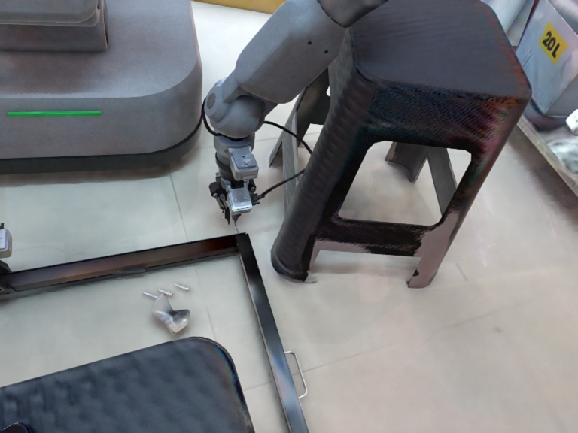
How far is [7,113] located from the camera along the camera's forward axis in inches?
33.92

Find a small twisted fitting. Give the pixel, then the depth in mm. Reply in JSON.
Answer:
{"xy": [179, 316], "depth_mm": 865}

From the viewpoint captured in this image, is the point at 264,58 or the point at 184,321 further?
the point at 184,321

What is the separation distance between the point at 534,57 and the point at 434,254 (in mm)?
739

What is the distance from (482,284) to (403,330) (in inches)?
9.76

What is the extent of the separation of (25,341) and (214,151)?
59.1 cm

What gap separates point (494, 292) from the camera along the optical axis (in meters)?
1.088

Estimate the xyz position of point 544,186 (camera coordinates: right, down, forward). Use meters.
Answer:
(0.722, -0.084, 1.330)

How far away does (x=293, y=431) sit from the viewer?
0.794 meters

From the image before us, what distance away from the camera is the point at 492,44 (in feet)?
2.508

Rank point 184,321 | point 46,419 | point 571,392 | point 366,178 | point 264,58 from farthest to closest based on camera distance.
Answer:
point 366,178
point 571,392
point 184,321
point 264,58
point 46,419

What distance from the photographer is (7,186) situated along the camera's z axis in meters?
1.021

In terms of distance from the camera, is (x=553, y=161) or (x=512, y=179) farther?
(x=512, y=179)

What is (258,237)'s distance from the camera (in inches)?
41.74

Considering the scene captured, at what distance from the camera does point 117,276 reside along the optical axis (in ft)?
3.047

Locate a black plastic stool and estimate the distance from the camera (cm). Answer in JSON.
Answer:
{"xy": [406, 88], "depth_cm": 66.4}

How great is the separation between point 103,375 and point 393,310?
2.468 ft

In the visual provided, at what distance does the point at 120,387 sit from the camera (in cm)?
35.8

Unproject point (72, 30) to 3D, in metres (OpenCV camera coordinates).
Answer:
(-0.406, -0.350, 0.883)
